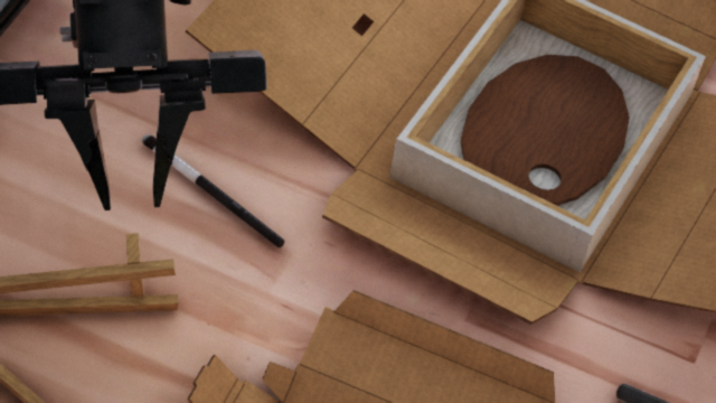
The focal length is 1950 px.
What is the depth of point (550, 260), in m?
1.38
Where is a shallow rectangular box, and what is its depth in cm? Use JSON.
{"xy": [424, 147], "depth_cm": 137.2}
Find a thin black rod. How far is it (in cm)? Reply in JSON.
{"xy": [212, 188], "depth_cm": 137.3}
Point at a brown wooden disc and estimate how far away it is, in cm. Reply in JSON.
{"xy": [538, 100], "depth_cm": 146.2}
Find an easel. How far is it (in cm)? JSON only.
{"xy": [20, 281], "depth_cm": 125.2}
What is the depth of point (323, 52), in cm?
144.4
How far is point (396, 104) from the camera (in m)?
1.45
